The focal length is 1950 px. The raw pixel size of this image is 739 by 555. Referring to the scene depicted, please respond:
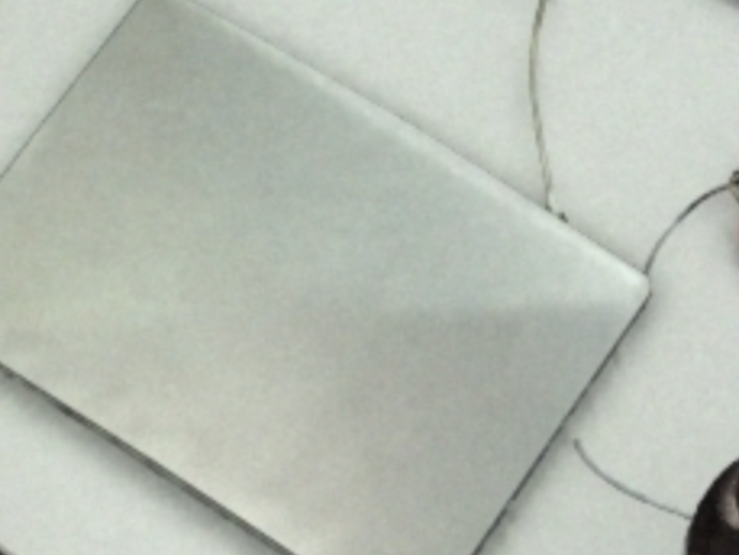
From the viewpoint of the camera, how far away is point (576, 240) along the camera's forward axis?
0.997 meters

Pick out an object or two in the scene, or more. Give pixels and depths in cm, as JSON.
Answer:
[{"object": "silver laptop", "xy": [282, 314], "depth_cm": 98.6}]

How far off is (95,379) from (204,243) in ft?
0.293

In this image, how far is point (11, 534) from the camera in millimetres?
972

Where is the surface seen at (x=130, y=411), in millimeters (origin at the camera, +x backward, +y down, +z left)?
(-971, 67, 119)

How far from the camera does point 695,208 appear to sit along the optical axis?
1017mm

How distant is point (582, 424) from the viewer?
3.219ft

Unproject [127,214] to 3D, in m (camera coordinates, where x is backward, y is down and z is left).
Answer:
(-1.006, -0.032, 0.124)

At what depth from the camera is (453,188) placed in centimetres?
100.8

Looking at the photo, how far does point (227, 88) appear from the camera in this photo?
102.8 cm

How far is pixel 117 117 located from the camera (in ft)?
3.359

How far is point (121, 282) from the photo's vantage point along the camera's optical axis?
994mm

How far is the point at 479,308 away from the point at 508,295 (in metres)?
0.016
